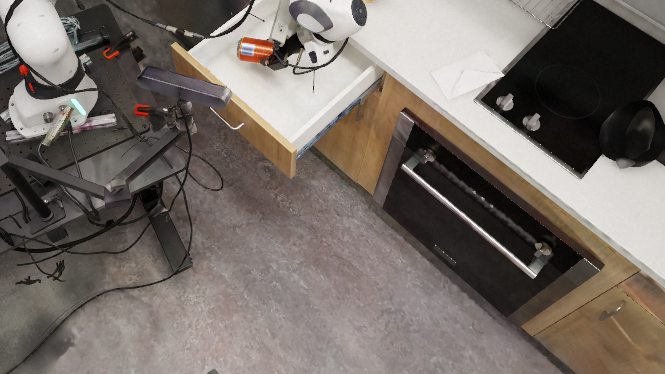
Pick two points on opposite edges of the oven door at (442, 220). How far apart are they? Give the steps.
Physical span ≈ 60.0 cm
Edge pixels: (381, 169), (547, 307)
Apparent span = √((547 - 381)² + (307 - 169)²) = 216 px
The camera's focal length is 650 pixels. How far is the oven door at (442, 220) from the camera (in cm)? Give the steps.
Distance from the camera = focal length × physical span / apparent span = 650 × 60.0 / 216 = 180.6 cm
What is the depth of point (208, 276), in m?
2.226
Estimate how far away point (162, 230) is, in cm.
223.0
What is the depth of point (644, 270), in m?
1.394
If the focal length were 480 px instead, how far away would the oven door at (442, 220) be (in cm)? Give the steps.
Distance from the camera = focal length × physical span / apparent span = 480 × 60.0 / 216 = 133.3 cm
